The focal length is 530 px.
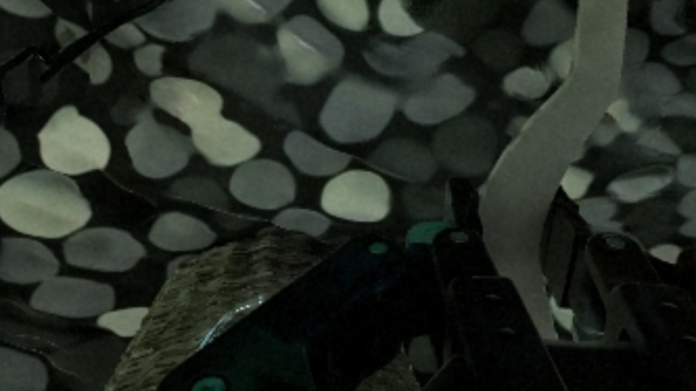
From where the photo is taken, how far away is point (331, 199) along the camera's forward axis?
35.7cm

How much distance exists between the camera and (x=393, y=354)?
0.400 feet

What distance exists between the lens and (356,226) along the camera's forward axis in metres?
0.382

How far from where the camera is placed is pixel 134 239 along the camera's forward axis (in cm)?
40.1

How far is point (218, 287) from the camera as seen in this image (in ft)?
1.205

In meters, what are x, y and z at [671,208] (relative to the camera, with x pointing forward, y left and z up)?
(0.354, -0.227, -0.007)

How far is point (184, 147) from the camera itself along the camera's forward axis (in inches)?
14.22

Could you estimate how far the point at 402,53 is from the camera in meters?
0.296

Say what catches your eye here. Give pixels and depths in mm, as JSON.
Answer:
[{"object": "long pale strip", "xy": [523, 168], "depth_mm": 138}]

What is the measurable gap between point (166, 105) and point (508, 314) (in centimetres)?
29.3

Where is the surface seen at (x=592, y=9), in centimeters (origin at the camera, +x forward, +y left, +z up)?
(11.8, -5.8, 4.4)

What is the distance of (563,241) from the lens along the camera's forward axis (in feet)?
0.436

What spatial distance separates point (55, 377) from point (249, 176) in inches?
11.37
